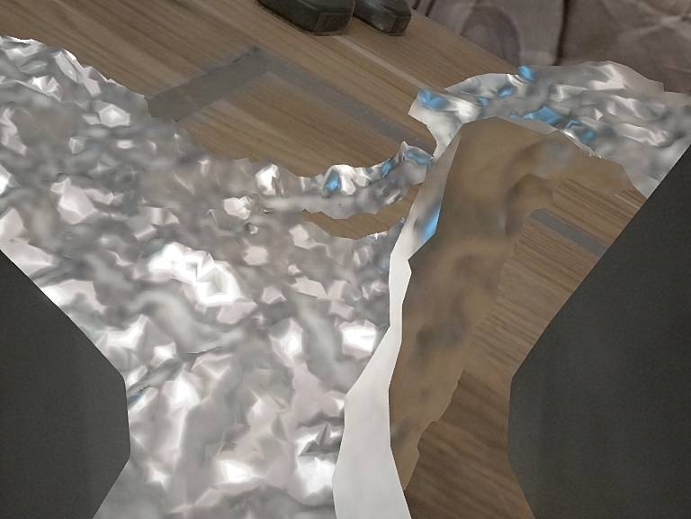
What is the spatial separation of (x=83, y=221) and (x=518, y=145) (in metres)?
0.115

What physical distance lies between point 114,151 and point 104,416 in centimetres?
12.2

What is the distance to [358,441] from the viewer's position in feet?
0.296

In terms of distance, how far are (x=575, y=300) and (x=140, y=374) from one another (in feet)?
0.319

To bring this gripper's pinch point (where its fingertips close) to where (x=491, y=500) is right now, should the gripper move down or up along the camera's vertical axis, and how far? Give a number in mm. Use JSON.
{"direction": "down", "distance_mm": 61}

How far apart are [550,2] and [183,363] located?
22.13 inches

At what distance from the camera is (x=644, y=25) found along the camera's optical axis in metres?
0.566

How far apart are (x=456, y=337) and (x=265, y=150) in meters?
0.231

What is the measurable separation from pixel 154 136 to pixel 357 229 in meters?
0.130

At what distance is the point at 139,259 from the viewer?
158 mm

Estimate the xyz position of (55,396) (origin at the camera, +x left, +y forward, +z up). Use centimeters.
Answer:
(3.0, 6.7, -1.4)

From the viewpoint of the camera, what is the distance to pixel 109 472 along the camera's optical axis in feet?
0.269

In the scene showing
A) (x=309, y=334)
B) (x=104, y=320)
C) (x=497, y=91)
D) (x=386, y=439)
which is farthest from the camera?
(x=497, y=91)

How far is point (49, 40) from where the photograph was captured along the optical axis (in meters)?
0.326

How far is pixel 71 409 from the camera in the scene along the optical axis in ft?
0.233

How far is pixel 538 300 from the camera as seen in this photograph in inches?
13.04

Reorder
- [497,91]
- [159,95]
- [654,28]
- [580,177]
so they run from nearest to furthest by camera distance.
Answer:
[580,177], [497,91], [159,95], [654,28]

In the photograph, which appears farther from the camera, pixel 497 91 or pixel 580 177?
pixel 497 91

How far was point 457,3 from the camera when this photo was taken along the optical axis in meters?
0.621

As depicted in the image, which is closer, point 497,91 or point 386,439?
point 386,439

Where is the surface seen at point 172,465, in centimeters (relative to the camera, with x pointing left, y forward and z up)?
(3.3, 12.5, -3.9)

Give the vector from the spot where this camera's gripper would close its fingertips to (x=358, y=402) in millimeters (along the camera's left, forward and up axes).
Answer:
(-5, 3, 1)

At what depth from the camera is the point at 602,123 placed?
0.474ft

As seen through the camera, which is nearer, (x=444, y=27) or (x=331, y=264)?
(x=331, y=264)

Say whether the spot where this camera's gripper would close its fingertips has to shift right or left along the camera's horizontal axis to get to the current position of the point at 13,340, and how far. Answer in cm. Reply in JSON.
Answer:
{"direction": "left", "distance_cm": 2.6}

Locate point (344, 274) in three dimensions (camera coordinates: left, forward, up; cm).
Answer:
(0.0, 18.5, -0.4)

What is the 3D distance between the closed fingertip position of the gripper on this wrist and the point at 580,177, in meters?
0.056
